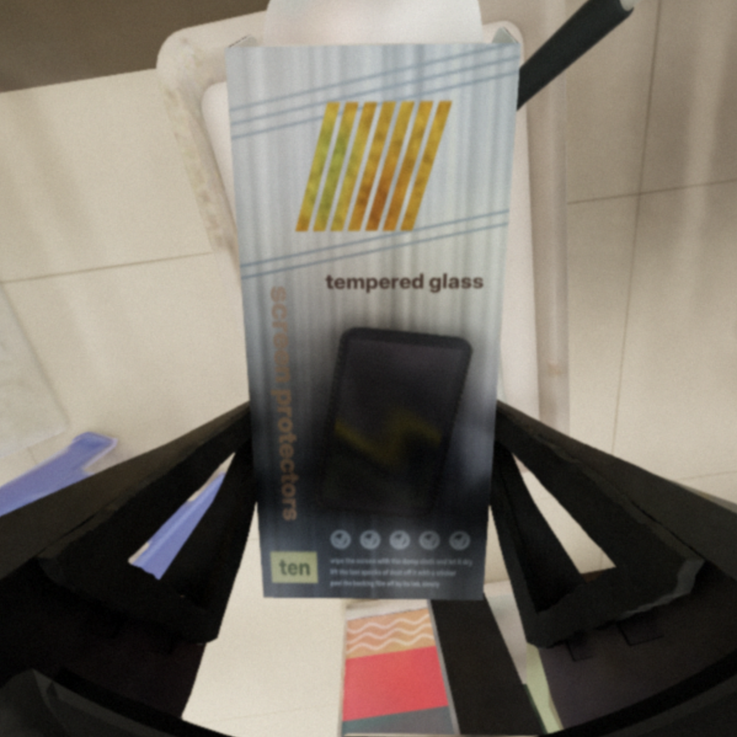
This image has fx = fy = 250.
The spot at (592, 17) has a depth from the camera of 13.0 centimeters.
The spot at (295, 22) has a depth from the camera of 9.0 centimeters.
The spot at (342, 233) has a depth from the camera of 7.6 centimeters.
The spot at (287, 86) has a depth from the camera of 7.2 centimeters.
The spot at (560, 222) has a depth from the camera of 21.8 centimeters.
